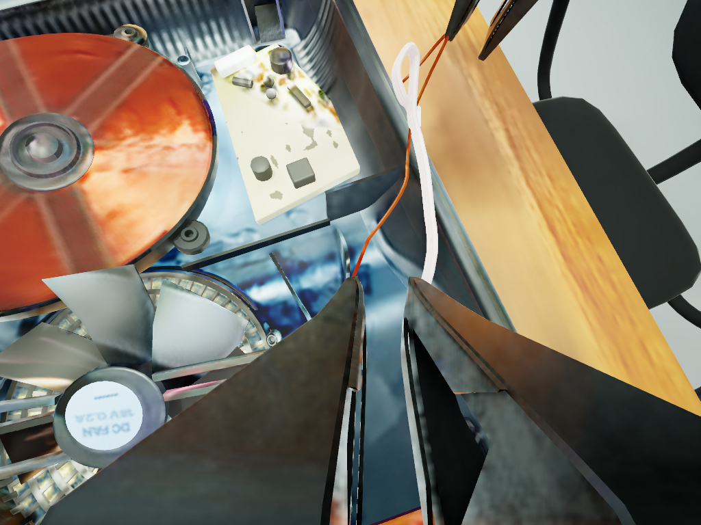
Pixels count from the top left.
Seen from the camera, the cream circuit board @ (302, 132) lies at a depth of 7.7 in.
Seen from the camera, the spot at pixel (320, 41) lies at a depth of 8.4 in.
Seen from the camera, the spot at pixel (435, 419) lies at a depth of 3.1 in.
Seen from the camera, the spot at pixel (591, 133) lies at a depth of 22.6 in.
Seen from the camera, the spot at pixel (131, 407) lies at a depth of 5.1 in.
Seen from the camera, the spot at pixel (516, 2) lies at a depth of 5.3 in.
